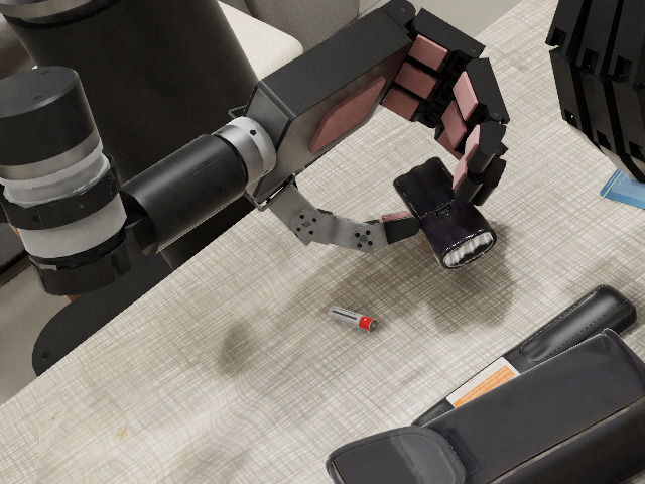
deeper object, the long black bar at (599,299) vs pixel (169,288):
Pixel (169,288)
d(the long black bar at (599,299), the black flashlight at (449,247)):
11.7 centimeters
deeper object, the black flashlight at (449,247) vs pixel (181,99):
Pixel (181,99)
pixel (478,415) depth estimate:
92.8 centimeters
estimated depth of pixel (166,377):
115.6 centimeters
